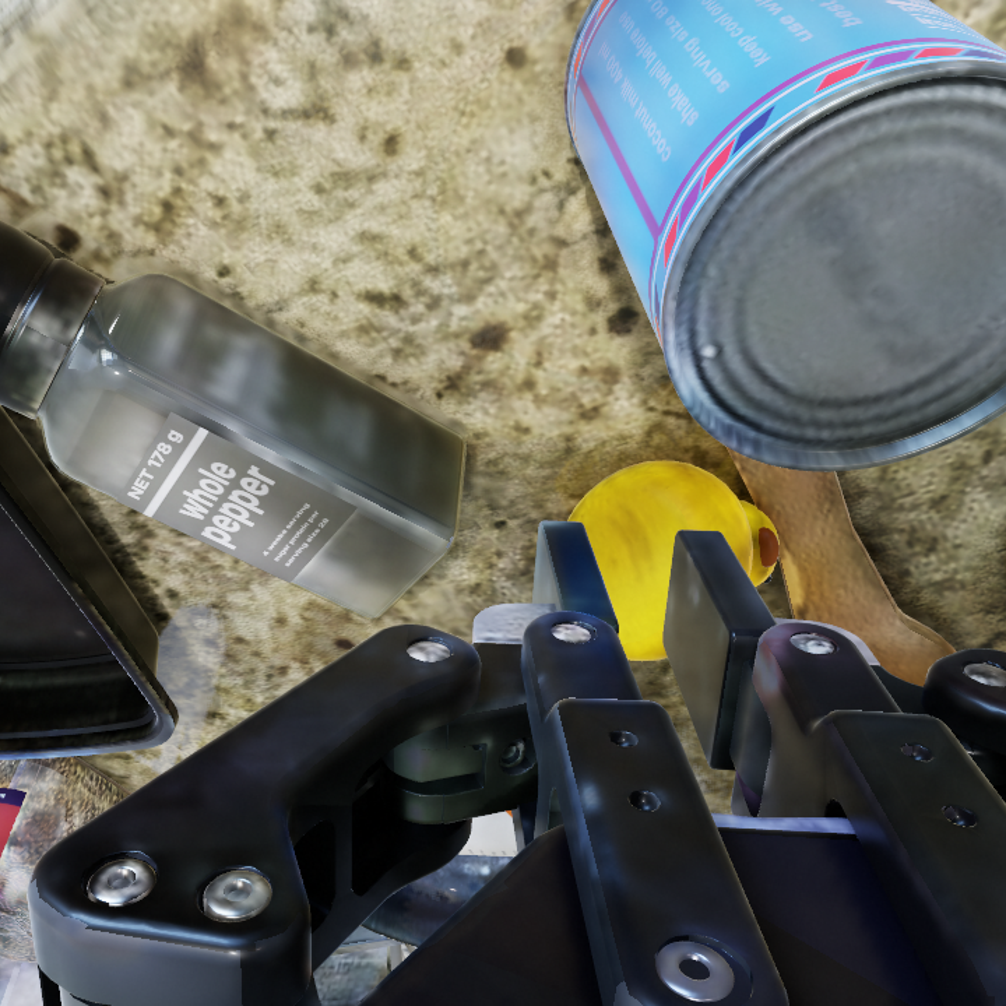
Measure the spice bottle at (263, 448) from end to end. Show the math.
Real span ~ 12.7 cm
Endpoints: (68, 350), (453, 543)
Apparent span = sqrt((453 - 68)**2 + (543 - 350)**2) = 431 px
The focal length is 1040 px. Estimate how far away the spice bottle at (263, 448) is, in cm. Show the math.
Distance = focal length * real span / apparent span = 1040 * 12.7 / 431 = 30.6 cm
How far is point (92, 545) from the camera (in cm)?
41.5
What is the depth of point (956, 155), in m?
0.160
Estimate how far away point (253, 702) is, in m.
0.497
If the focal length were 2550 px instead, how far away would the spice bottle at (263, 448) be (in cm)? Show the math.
Distance = focal length * real span / apparent span = 2550 * 12.7 / 431 = 75.1 cm
